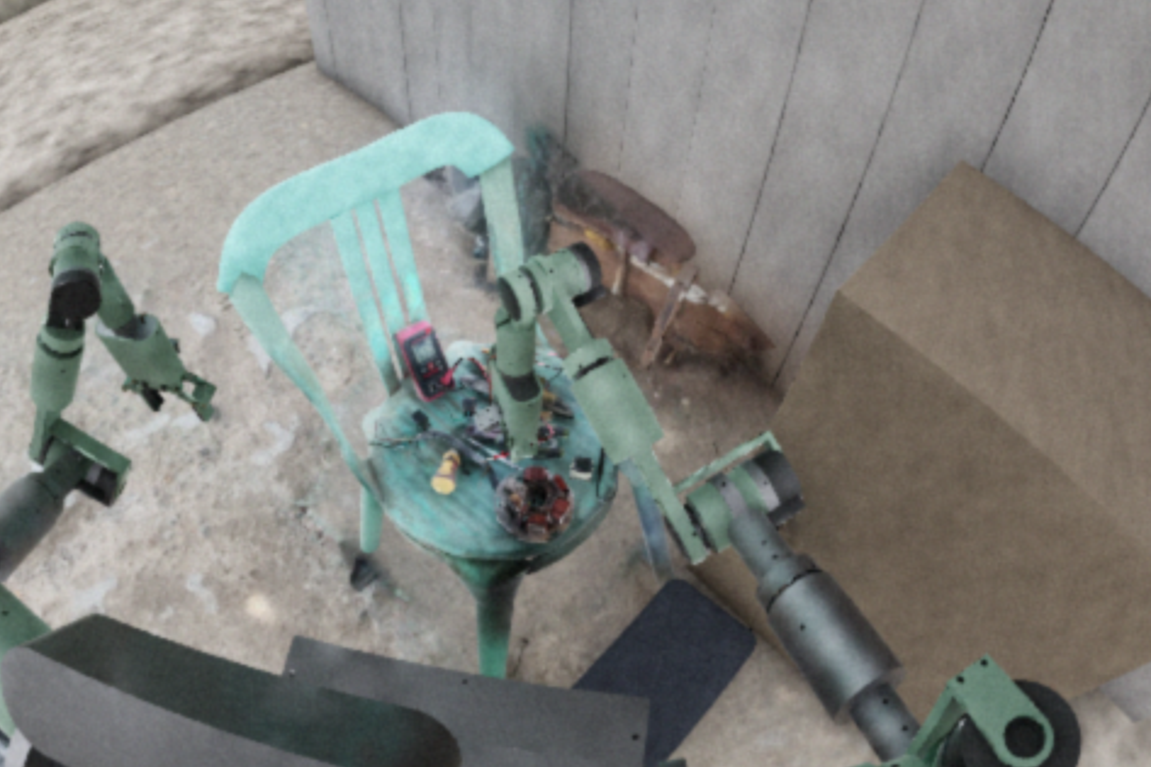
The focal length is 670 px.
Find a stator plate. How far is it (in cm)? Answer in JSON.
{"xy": [531, 517], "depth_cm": 92.8}
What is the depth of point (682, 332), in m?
1.669
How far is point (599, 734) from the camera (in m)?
0.814
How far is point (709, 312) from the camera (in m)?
1.611
